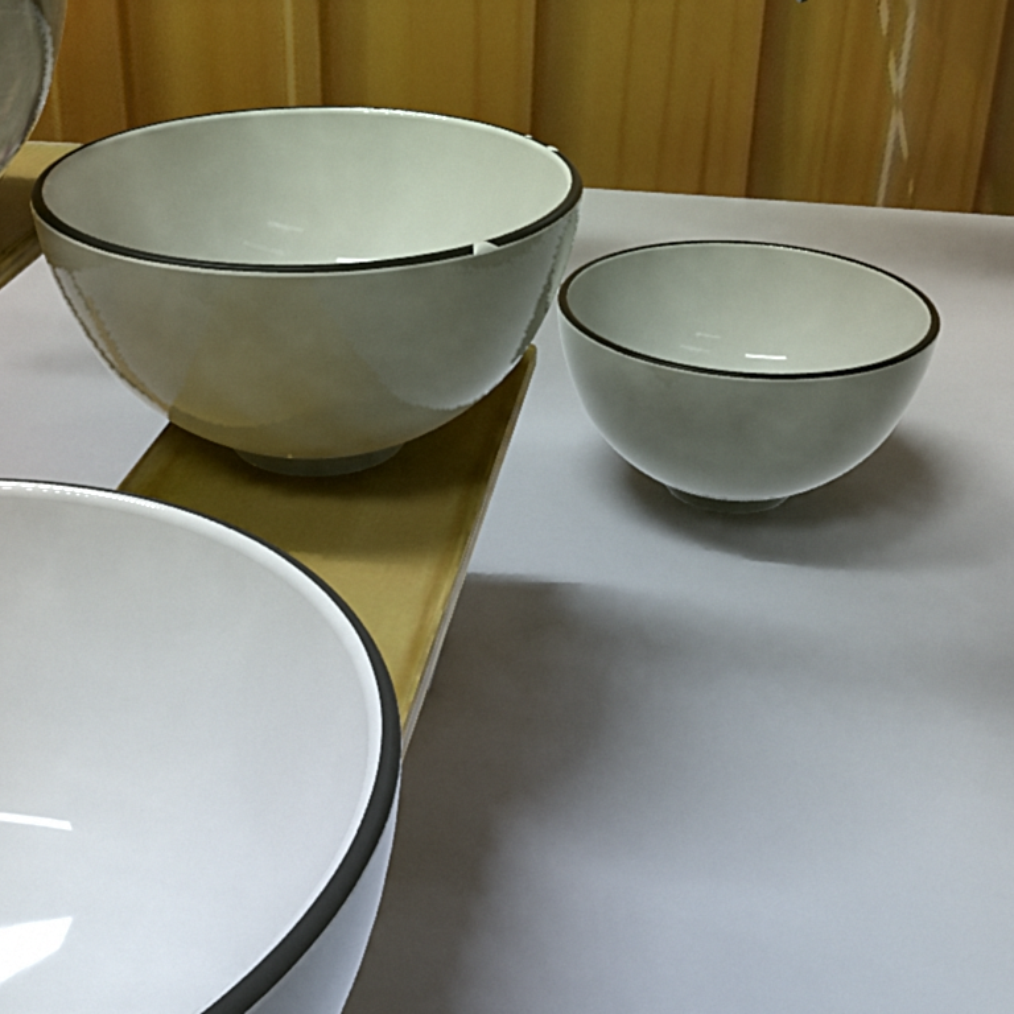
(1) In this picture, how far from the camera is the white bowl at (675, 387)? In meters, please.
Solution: about 0.442m
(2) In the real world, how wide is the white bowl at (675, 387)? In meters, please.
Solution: about 0.101m
